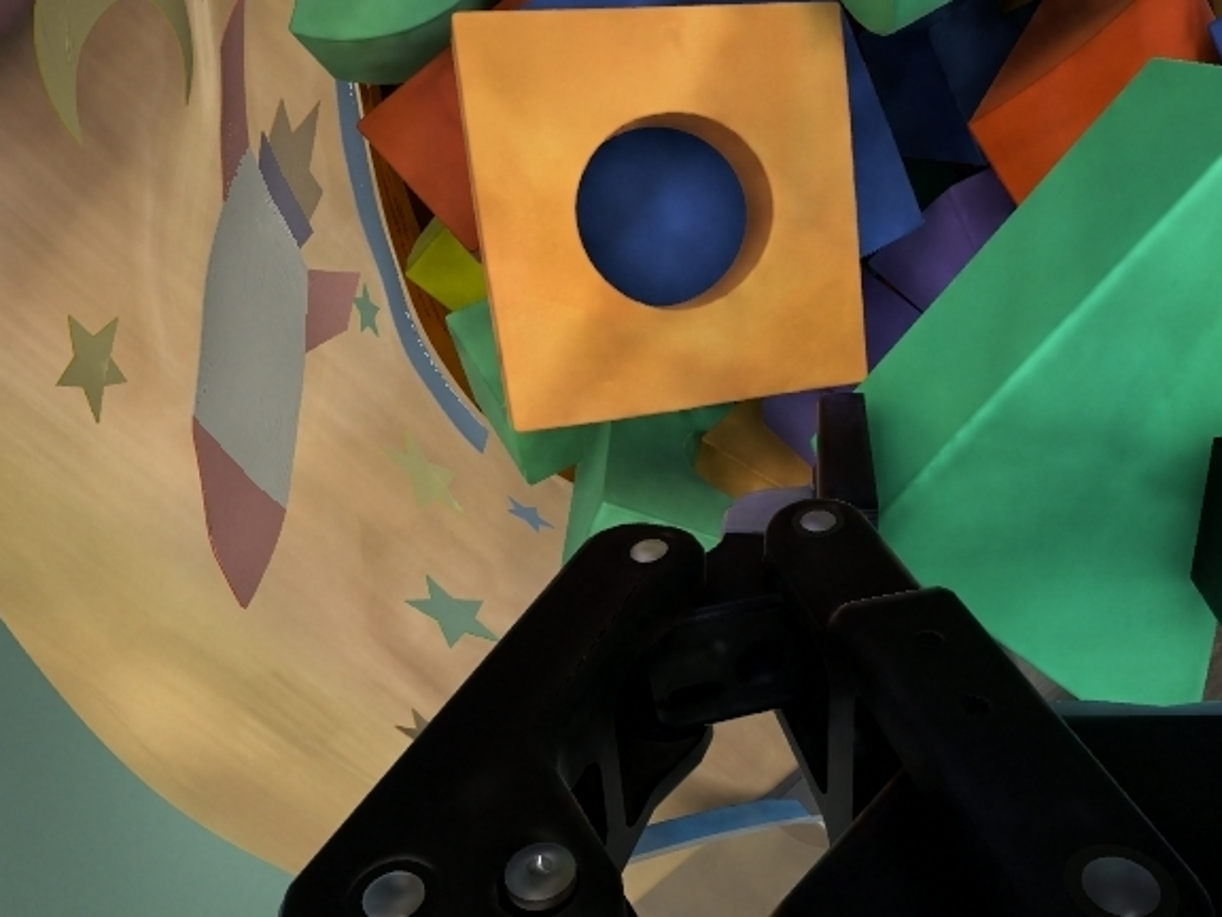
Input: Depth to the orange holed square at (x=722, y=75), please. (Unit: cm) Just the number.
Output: 21
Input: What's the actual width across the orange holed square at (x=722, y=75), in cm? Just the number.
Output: 7
